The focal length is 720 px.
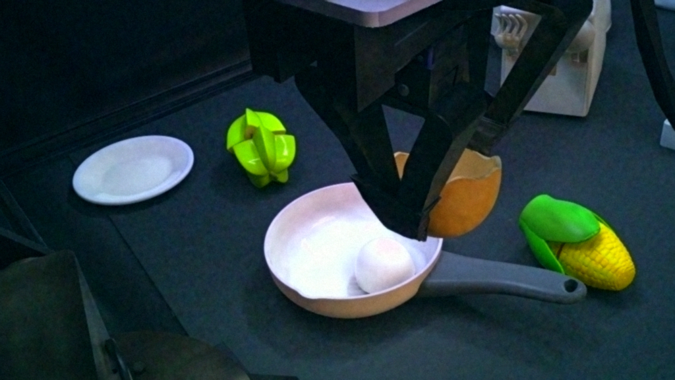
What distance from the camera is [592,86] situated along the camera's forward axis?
0.60m

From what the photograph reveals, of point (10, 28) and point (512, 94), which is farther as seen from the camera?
point (10, 28)

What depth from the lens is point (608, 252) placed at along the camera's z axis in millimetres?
427

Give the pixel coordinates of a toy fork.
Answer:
(515,38)

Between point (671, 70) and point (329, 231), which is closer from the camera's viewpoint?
point (329, 231)

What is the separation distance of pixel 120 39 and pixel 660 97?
1.949 ft

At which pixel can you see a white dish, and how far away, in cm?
[126, 169], 61.4 cm

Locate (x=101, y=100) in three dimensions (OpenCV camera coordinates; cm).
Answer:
(-22.1, -8.3, 67.4)

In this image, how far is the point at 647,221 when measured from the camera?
1.628 ft

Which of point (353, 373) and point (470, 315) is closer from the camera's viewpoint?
point (353, 373)

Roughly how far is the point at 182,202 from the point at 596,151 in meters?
0.33

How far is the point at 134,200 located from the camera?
56.2cm

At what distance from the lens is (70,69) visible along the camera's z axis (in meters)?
0.64

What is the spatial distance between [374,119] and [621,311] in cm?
27.3

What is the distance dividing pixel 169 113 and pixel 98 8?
0.12 meters

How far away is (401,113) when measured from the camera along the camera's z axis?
2.131ft

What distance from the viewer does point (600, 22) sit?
1.911 ft

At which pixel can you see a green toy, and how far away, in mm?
(271, 150), 554 mm

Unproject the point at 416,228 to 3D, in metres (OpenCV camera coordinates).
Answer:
(0.027, 0.013, 0.245)

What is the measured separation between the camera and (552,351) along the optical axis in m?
0.41
